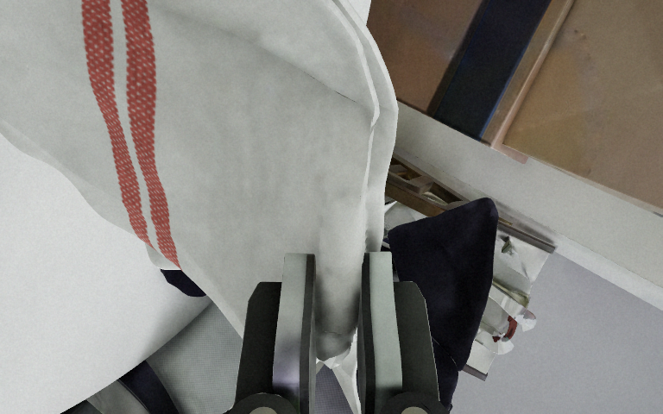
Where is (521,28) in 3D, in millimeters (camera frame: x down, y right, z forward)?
(-409, 436, 1493)

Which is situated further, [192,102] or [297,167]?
[192,102]

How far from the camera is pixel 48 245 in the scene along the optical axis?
0.671 metres

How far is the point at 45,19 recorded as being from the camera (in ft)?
0.601

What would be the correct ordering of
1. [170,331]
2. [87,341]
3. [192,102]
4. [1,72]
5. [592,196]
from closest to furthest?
[192,102], [1,72], [87,341], [170,331], [592,196]

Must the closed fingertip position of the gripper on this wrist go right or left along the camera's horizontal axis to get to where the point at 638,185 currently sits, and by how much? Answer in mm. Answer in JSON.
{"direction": "right", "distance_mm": 660}

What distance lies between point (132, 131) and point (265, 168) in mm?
49

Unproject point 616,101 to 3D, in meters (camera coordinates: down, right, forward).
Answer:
(-0.231, 0.623, 1.422)

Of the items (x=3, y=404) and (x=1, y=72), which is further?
(x=3, y=404)

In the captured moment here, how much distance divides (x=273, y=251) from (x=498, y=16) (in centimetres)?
148.5

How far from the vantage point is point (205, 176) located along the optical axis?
0.179m

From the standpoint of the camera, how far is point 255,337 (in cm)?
12.8

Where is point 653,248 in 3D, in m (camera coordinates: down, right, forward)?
(0.109, 0.835, 1.691)

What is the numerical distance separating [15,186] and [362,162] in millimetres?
561

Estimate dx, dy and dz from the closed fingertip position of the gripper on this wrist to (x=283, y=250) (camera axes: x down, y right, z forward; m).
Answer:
(-0.006, -0.013, 0.016)

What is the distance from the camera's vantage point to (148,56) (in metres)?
0.171

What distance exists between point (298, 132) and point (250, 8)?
29 millimetres

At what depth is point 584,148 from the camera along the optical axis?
1459mm

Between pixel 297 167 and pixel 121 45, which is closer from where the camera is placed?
pixel 297 167

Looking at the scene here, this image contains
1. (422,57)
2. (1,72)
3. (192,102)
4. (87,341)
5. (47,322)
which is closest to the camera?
(192,102)

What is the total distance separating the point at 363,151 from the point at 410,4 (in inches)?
63.00

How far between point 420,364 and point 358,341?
14 mm

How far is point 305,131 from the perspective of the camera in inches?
5.63

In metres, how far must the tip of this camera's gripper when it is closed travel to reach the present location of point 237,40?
0.060

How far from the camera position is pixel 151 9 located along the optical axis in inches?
6.33

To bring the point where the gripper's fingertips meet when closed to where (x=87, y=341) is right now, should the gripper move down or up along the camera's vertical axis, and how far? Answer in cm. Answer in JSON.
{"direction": "down", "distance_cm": 14.6}

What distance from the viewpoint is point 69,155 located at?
0.224 m
